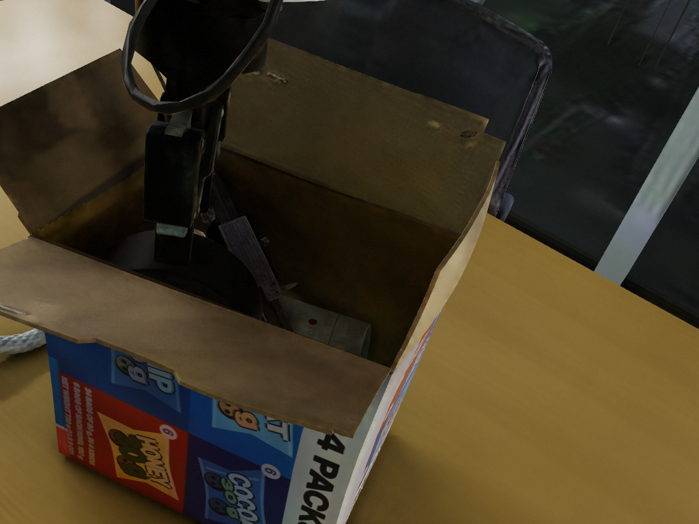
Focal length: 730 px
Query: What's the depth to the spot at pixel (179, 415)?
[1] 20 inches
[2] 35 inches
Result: 1
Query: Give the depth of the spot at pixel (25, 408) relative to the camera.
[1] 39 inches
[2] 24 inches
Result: 2
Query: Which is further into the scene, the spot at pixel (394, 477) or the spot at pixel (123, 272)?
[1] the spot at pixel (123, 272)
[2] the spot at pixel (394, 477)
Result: 2
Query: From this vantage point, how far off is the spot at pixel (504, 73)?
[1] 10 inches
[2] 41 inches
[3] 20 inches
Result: 2
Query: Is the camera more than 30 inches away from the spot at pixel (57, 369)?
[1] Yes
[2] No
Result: 2
